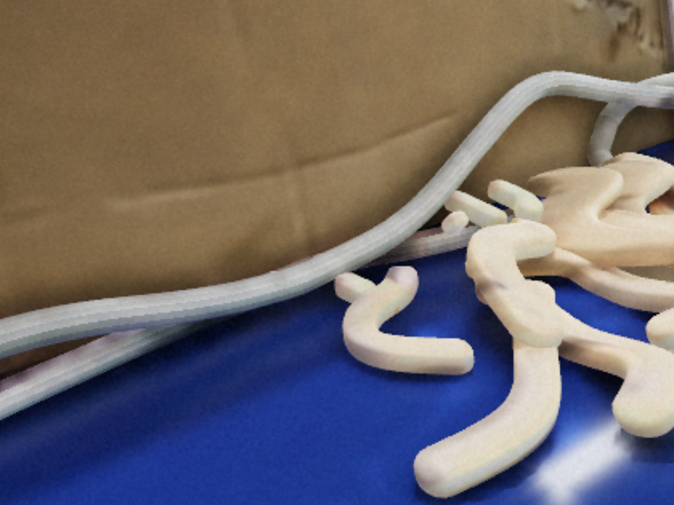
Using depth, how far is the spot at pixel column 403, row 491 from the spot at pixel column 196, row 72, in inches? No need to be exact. 5
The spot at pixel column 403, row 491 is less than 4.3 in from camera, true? no
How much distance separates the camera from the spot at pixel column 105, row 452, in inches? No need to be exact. 6
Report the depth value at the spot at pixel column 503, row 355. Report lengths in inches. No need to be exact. 7
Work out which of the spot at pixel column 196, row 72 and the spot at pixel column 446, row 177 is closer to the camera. spot at pixel column 196, row 72
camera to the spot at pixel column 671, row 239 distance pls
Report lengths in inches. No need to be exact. 8
